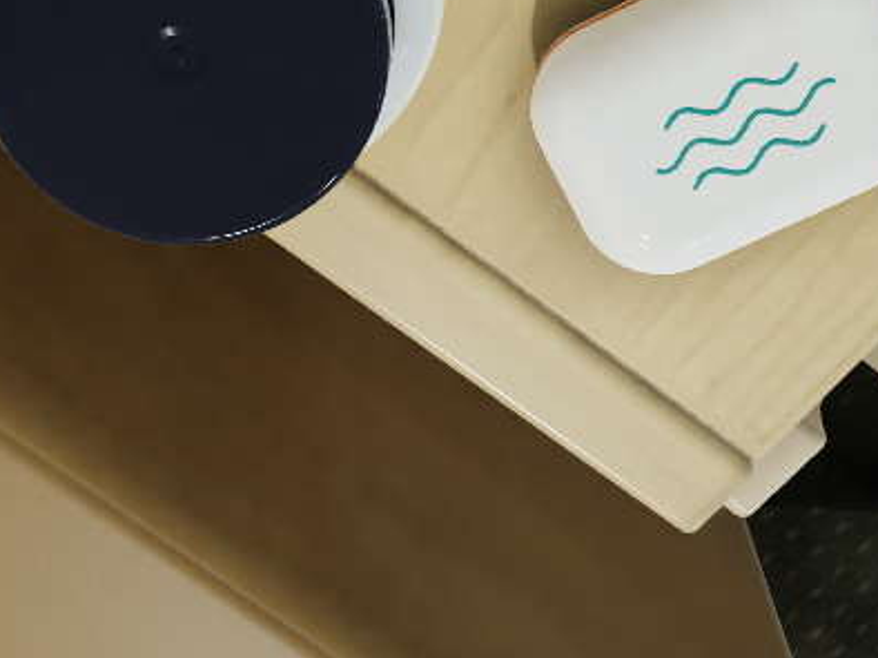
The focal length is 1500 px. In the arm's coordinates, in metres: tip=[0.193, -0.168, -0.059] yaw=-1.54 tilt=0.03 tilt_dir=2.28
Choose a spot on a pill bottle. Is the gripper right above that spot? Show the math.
Pill bottle: at (208, 23)
Going straight down, the gripper lands at: (359, 154)
Offset right in the image ≈ -0.014 m
Offset up in the image ≈ 0.013 m
Image right, in the arm's axes = (cos(yaw), sin(yaw)) = (cos(-1.54), sin(-1.54)) = (0.031, -1.000)
Image up, in the arm's axes = (-sin(yaw), cos(yaw)) = (1.000, 0.031)
Move = offset right × image right + offset up × image up = -0.014 × (0.031, -1.000) + 0.013 × (1.000, 0.031) = (0.013, 0.014) m
New position = tip + move = (0.193, -0.168) + (0.013, 0.014) = (0.206, -0.154) m
Length of the move = √(0.013² + 0.014²) = 0.019 m
Lined up (within 0.02 m)? 0.019 < 0.02, so yes
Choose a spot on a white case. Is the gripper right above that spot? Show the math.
White case: at (714, 59)
Going straight down, the gripper lands at: (359, 154)
Offset right in the image ≈ 0.049 m
Offset up in the image ≈ -0.017 m (as if seen from straight overhead; perspective puts the point's pixel above the landing spot)
Image right, in the arm's axes = (cos(yaw), sin(yaw)) = (cos(-1.54), sin(-1.54)) = (0.031, -1.000)
Image up, in the arm's axes = (-sin(yaw), cos(yaw)) = (1.000, 0.031)
Move = offset right × image right + offset up × image up = 0.049 × (0.031, -1.000) + (-0.017) × (1.000, 0.031) = (-0.015, -0.050) m
New position = tip + move = (0.193, -0.168) + (-0.015, -0.050) = (0.178, -0.218) m
Length of the move = √((-0.015)² + (-0.050)²) = 0.052 m
Lined up (within 0.02 m)? 0.052 ≥ 0.02, so no
